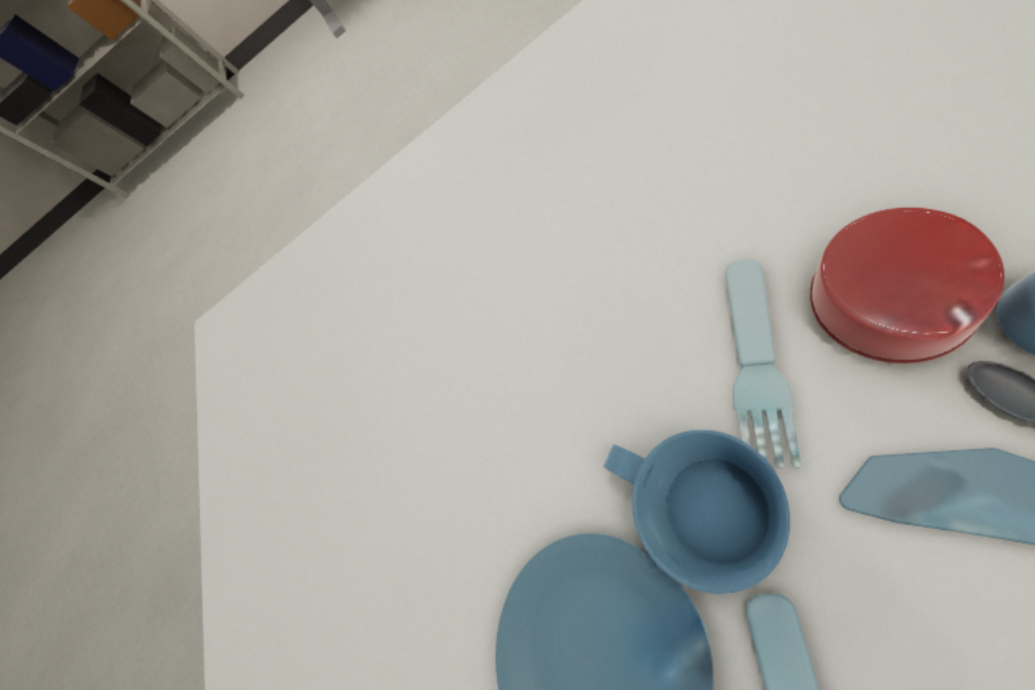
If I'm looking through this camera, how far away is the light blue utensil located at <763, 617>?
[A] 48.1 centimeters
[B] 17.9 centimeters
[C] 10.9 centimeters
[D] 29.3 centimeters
B
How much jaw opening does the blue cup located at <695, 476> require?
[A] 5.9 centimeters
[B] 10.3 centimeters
A
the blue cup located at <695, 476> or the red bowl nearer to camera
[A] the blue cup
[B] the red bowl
B
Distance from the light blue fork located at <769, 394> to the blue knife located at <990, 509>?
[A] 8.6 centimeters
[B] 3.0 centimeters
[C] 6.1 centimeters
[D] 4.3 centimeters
A
